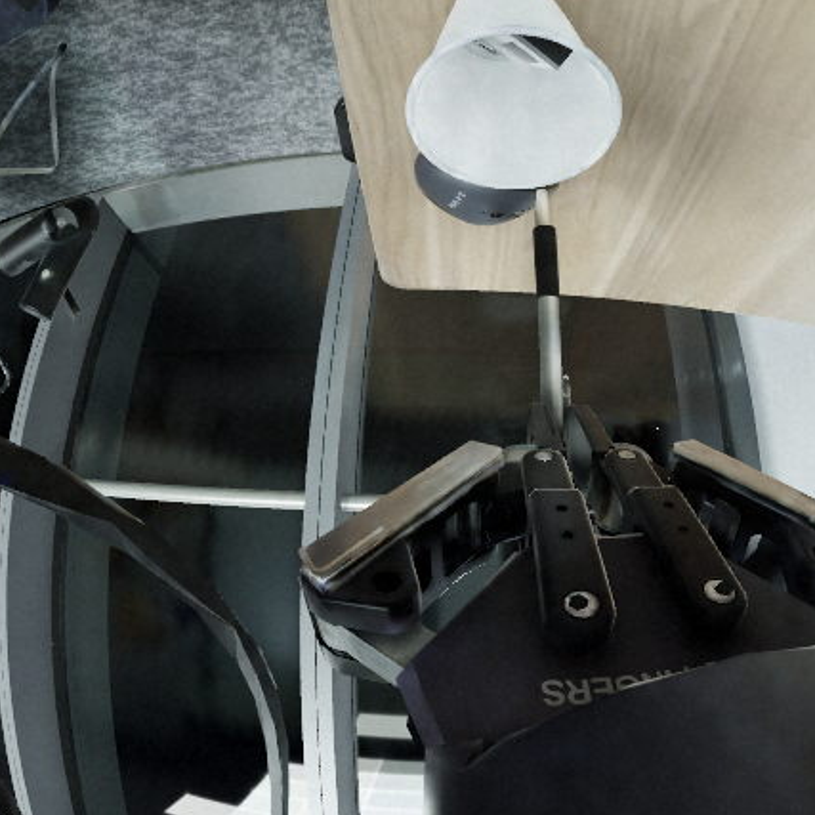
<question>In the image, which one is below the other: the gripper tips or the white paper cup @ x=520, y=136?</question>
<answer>The gripper tips appear below the white paper cup @ x=520, y=136 in the image.</answer>
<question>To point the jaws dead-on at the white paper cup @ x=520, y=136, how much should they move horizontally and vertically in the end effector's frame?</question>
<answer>Aligning the claw with the white paper cup @ x=520, y=136 in the end effector's frame takes 0.7 centimetres left and 11.6 centimetres up.</answer>
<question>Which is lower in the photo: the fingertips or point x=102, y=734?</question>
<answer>In the photo, point x=102, y=734 appears lower than the fingertips.</answer>
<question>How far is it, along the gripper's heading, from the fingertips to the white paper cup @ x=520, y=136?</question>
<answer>To be level with the white paper cup, the gripper must still advance 10.2 centimetres.</answer>
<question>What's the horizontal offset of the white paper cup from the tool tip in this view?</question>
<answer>The left/right gap between the gripper fingers and the white paper cup measures 0.7 centimetres left.</answer>
